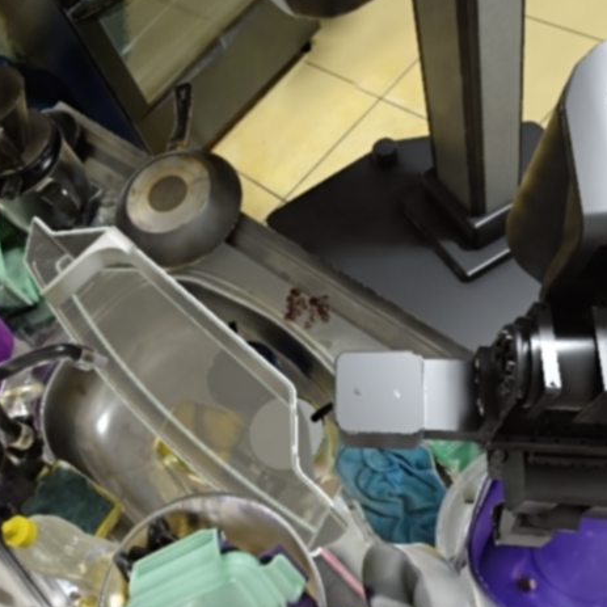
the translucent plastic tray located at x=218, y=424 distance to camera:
918 mm
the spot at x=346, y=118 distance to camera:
2177 mm
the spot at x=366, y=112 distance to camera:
2172 mm
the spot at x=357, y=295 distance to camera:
955 mm
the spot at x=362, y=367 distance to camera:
404 mm
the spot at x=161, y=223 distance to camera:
1031 mm
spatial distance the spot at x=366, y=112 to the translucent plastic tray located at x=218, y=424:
1466 mm
